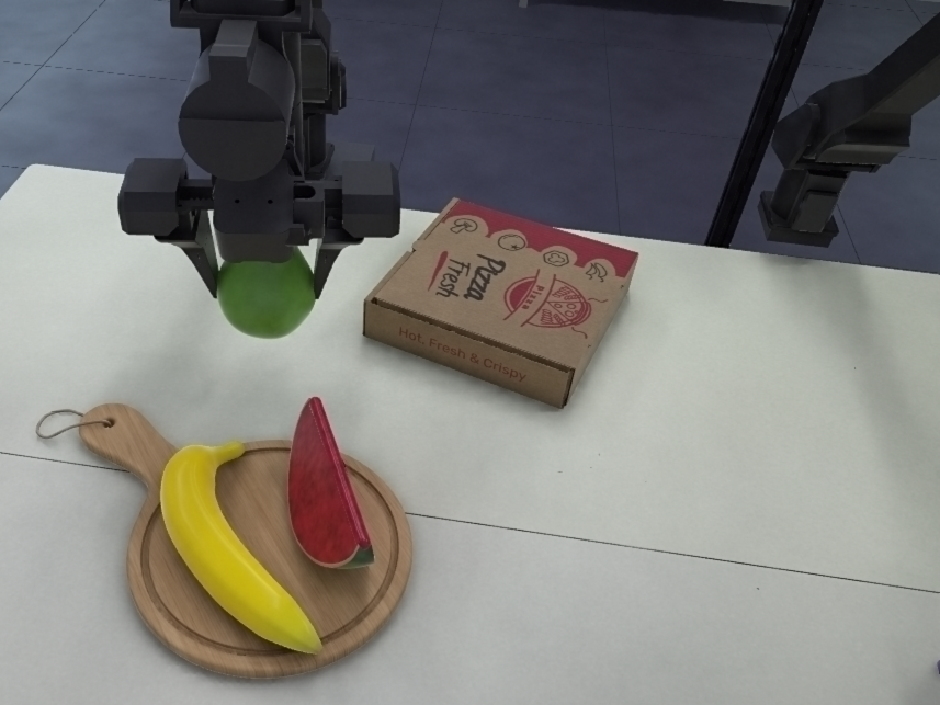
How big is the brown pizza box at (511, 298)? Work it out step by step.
Actual size ~ 18.5 cm
Endpoints: (401, 257), (605, 333)
Apparent size = sqrt((605 - 401)**2 + (333 - 257)**2) = 218 px
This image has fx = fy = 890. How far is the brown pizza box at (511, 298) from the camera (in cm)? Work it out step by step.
Distance from the camera = focal length * actual size / apparent size = 890 * 18.5 / 218 = 75.5 cm
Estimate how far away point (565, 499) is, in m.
0.644
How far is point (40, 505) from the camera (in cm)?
62.2
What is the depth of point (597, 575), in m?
0.599
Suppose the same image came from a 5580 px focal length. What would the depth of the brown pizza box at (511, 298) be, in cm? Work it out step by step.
Distance from the camera = focal length * actual size / apparent size = 5580 * 18.5 / 218 = 473.5 cm
